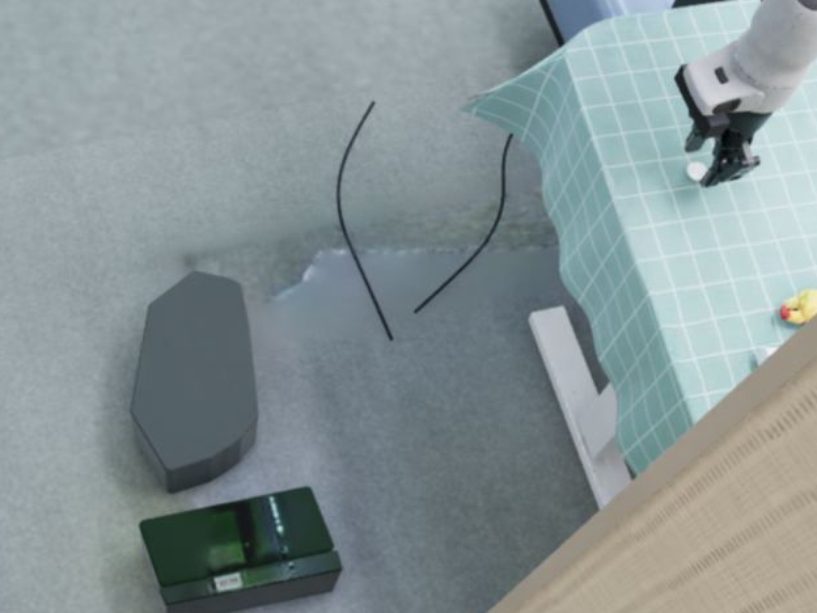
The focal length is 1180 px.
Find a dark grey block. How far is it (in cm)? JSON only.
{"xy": [187, 364], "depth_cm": 210.4}
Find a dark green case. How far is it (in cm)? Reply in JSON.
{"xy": [231, 541], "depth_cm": 197.7}
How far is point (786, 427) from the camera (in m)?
1.059
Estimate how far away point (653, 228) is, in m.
1.544
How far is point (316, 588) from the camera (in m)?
2.060
